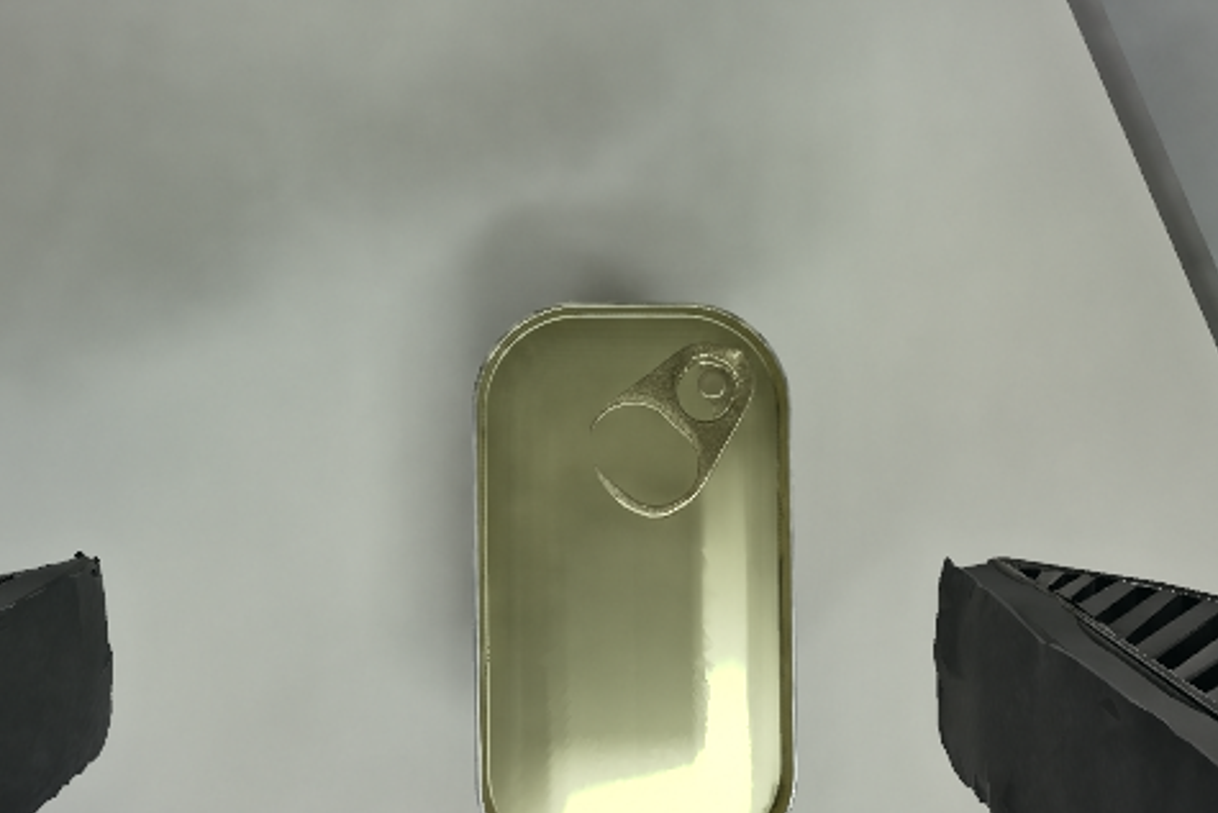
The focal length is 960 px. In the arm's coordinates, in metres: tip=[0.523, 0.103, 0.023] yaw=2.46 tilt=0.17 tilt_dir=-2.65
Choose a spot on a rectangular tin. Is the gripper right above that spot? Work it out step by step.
Rectangular tin: at (570, 601)
Spot straight below the gripper: (541, 583)
Offset right in the picture ≈ 0.005 m
Offset up in the picture ≈ -0.003 m
Picture right, in the arm's axes = (cos(yaw), sin(yaw)) = (cos(2.46), sin(2.46)) = (-0.777, 0.630)
Picture up, in the arm's axes = (-sin(yaw), cos(yaw)) = (-0.630, -0.777)
Move = offset right * picture right + offset up * picture up = 0.005 * (-0.777, 0.630) + (-0.003) * (-0.630, -0.777) = (-0.002, 0.005) m
Goal = tip + move = (0.523, 0.103) + (-0.002, 0.005) = (0.521, 0.108) m
Distance to move = sqrt((-0.002)^2 + 0.005^2) = 0.005 m
Lined up (within 0.02 m)? 0.005 < 0.02, so yes
